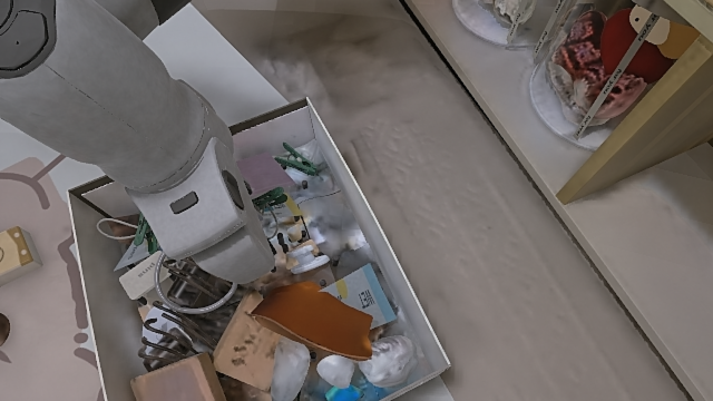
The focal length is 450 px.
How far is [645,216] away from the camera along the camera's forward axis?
21.69 inches

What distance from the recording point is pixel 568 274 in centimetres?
54.4

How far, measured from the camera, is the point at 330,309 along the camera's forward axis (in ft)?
1.47

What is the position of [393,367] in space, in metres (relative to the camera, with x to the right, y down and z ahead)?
(0.035, 0.156, 0.425)

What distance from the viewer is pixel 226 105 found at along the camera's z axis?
0.65m

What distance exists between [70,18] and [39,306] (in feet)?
1.41

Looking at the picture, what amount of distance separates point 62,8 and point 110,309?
31.8 centimetres

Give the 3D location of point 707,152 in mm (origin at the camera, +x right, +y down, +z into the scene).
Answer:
(463, -64, 597)

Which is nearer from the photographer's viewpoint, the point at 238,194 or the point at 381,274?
the point at 238,194

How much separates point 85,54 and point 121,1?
9.7 centimetres

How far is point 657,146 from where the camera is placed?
506 mm

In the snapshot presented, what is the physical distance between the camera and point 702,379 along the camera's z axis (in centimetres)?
46.4

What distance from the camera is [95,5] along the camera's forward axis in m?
0.25

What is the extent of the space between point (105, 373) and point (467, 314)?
367 millimetres

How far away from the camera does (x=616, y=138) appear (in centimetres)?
44.6

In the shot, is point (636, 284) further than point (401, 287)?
Yes

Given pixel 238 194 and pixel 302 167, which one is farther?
pixel 302 167
